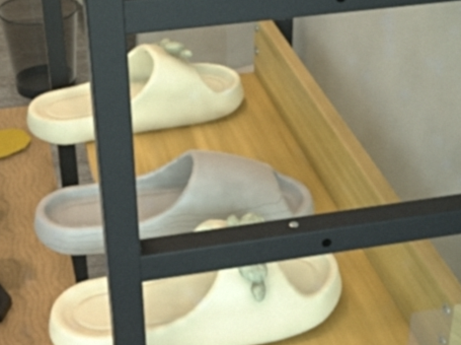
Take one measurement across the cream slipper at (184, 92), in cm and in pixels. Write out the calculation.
Physical size ≈ 9.4 cm
Edge pixels: (177, 42), (190, 124)
Size in pixels = √((190 − 177)² + (124 − 42)²) = 83 px
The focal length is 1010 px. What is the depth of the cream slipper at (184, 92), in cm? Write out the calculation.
Distance = focal length × physical size / size in pixels = 1010 × 9.4 / 83 = 114.4 cm
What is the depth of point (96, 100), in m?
0.597
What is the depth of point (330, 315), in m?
0.872
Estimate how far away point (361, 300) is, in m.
0.890
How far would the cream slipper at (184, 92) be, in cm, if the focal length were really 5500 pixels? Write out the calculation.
Distance = focal length × physical size / size in pixels = 5500 × 9.4 / 83 = 622.9 cm
